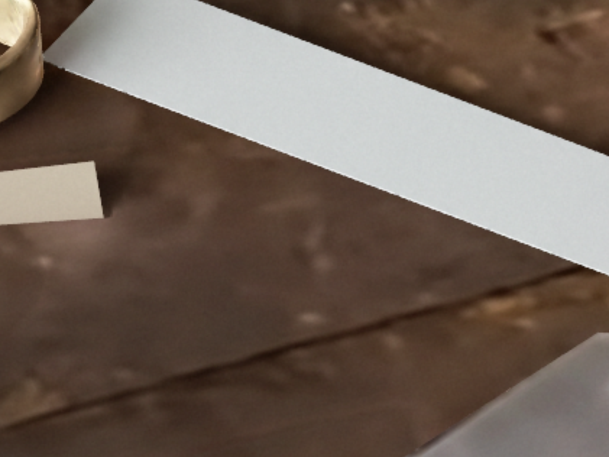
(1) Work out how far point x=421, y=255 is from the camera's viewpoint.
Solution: 503 millimeters
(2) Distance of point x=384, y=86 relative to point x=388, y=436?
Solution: 74 millimeters
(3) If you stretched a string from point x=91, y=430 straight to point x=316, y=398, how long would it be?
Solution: 34 millimeters
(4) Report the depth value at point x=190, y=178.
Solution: 516 millimeters
